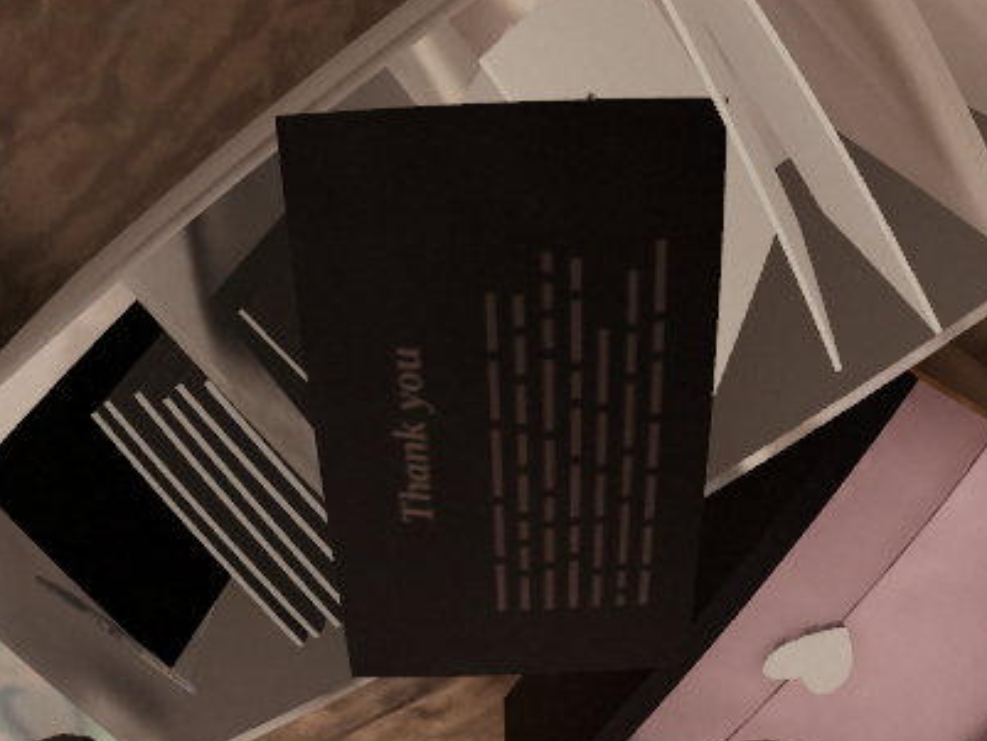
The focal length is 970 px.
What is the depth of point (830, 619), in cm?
24.2
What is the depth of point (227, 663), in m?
0.185
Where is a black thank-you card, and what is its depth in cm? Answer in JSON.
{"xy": [498, 451], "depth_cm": 13.1}
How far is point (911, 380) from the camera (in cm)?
17.0
